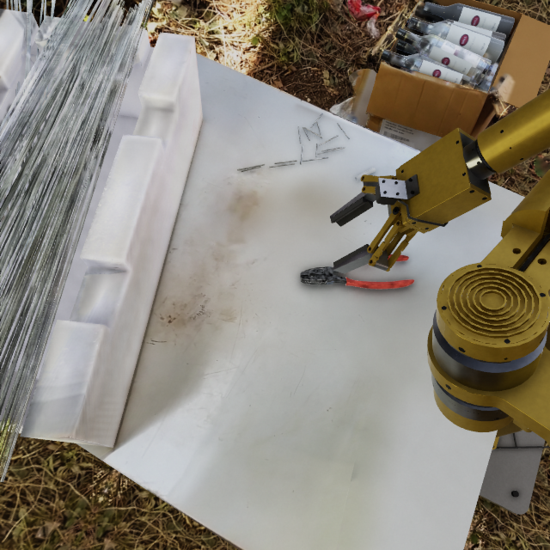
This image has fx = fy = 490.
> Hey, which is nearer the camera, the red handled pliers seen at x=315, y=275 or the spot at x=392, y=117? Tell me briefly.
The red handled pliers seen at x=315, y=275 are nearer.
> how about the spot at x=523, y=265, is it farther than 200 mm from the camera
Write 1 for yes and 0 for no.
1
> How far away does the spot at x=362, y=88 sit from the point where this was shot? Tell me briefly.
1918 mm or so.
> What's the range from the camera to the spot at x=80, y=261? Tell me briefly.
That's 784 mm.
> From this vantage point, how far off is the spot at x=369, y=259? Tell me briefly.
It's roughly 647 mm from the lens.
